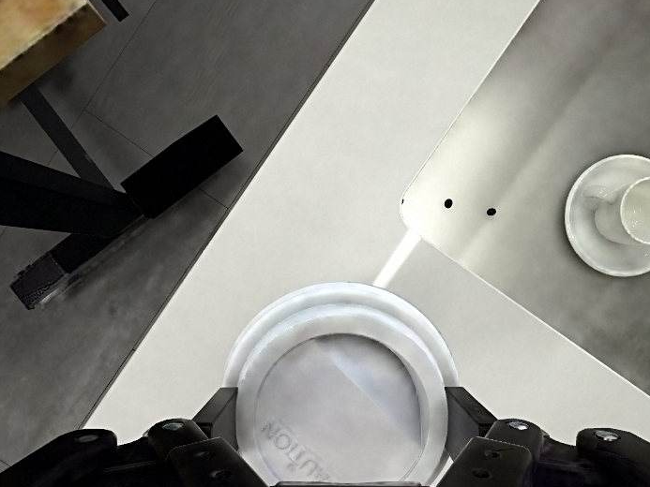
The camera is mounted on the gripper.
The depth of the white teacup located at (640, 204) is 43 centimetres.
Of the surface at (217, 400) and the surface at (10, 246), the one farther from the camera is the surface at (10, 246).
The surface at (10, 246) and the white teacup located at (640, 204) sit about 136 centimetres from each other.
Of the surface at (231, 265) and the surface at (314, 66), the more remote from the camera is the surface at (314, 66).
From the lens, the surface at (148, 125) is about 116 centimetres away.
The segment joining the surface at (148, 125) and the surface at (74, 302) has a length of 52 centimetres.
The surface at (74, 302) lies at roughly 114 centimetres from the camera.
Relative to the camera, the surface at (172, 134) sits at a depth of 116 centimetres.
